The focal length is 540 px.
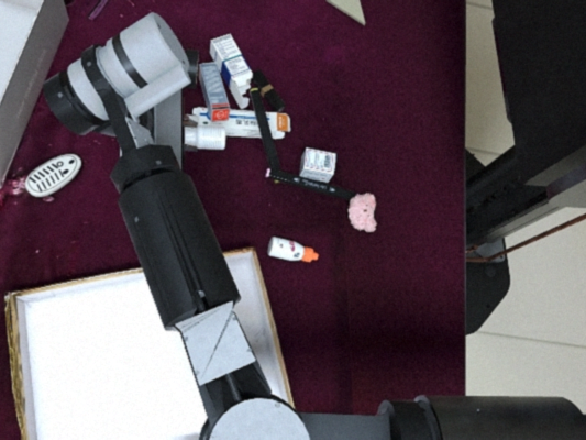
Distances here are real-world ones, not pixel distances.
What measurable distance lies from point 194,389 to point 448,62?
68.4cm

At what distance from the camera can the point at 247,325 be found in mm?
743

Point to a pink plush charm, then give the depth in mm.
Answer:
(364, 219), 805 mm

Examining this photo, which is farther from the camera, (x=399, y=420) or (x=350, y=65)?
(x=350, y=65)

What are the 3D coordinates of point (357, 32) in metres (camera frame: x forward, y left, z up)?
(0.931, -0.111, 0.322)

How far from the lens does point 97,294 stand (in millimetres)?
716

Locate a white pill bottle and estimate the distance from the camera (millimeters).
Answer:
(211,140), 774 millimeters

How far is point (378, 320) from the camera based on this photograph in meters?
0.785

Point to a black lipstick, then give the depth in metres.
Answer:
[265, 84], 0.846 metres

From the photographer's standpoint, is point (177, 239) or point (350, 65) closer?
point (177, 239)

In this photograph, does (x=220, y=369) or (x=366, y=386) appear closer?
(x=220, y=369)

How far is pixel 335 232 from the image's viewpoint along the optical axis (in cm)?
81.3

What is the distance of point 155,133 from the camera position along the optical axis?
1.985ft

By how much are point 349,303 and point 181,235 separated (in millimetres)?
429

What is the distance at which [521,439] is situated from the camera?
427mm

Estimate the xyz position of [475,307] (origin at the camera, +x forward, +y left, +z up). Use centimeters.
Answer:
(129.2, -43.3, -20.7)

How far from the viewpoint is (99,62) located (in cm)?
44.8

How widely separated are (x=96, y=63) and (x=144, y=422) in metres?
0.453

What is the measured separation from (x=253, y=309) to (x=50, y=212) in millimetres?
309

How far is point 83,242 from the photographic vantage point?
735mm
